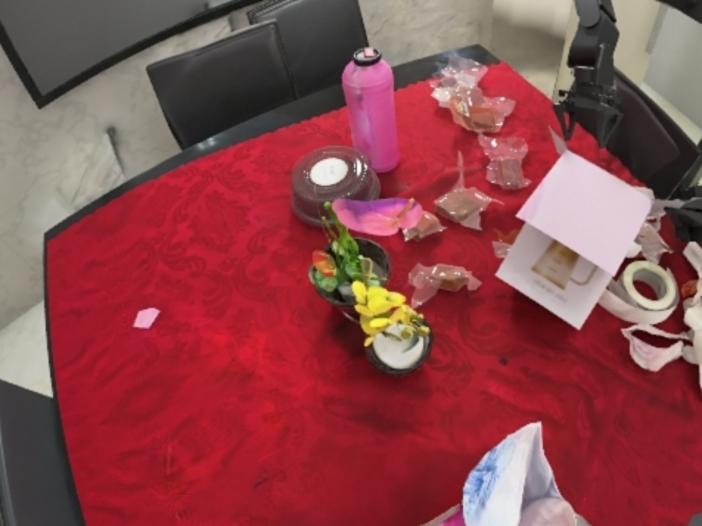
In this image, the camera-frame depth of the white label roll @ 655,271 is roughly 769mm.
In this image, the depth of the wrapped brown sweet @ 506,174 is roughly 973mm.
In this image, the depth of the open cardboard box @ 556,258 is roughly 670mm.
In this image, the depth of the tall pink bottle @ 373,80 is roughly 858mm.
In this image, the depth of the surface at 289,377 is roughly 809mm.
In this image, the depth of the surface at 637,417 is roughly 662mm.
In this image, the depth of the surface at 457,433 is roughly 705mm.
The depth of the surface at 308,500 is 681mm.
